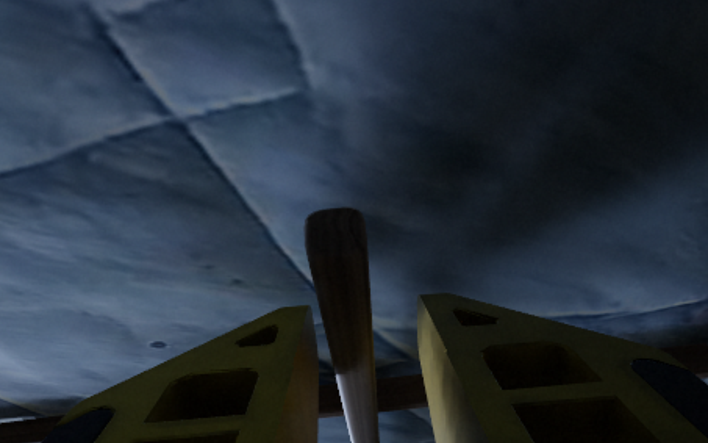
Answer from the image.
What's the depth of the wooden chopstick at (349, 320) in this frame (mm)?
77 millimetres
Does the spot at (341, 351) fall at a range of less than 70 millimetres from the camera? Yes or no?
No
Who's closer to the camera, the spot at (114, 442) or the spot at (305, 332)?
The spot at (114, 442)
Tell me how far into the scene the spot at (558, 423) sits, measured from the camera. (in mm)
62 millimetres
Depth of the spot at (461, 424) from the viewer (mm)?
68 millimetres
Work out how far the spot at (663, 360) is from the wooden chopstick at (349, 320). (in mm)
38 millimetres
Distance between the spot at (461, 424) and the spot at (560, 432) please
(in mm)
11 millimetres
Camera distance of the spot at (663, 360) (mm)?
66 millimetres
